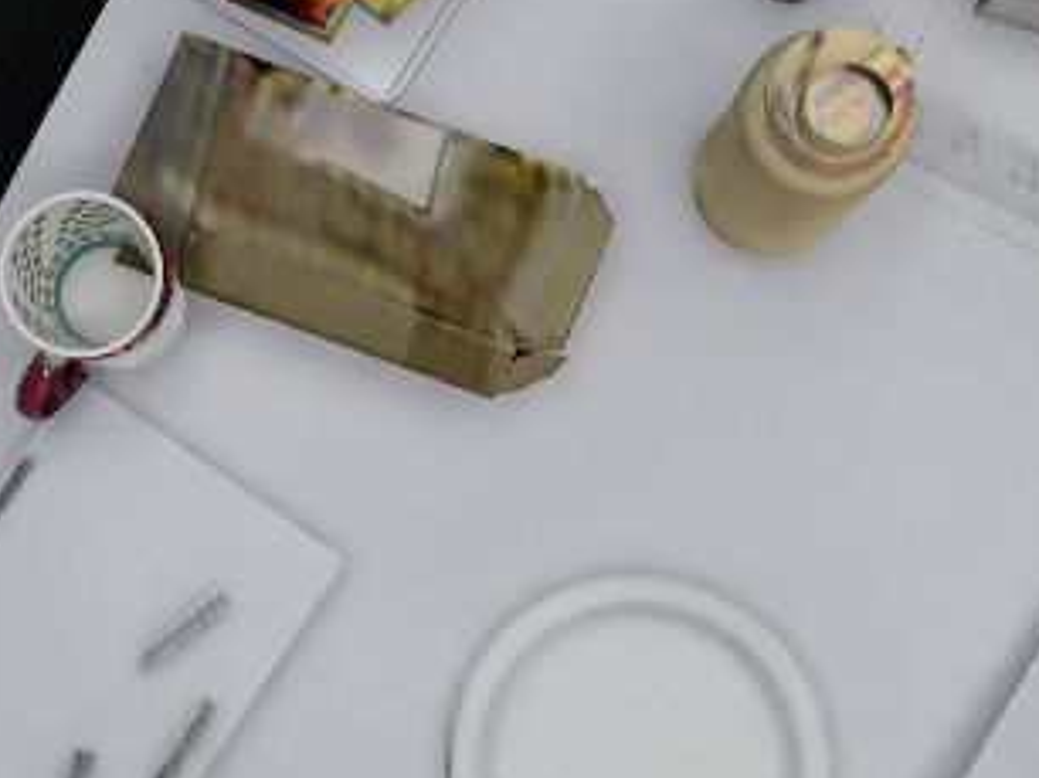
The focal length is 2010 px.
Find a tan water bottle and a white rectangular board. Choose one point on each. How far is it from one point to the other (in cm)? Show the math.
Tan water bottle: at (826, 140), depth ≈ 96.8 cm
White rectangular board: at (56, 620), depth ≈ 116.9 cm
Difference in the image plane ≈ 49.3 cm
Depth difference = 116.9 - 96.8 = 20.1 cm
Distance = sqrt(difference in the image plane^2 + depth difference^2) = sqrt(49.3^2 + 20.1^2) = 53.2 cm
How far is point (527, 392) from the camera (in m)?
1.203
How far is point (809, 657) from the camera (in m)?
1.174
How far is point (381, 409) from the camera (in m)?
1.202
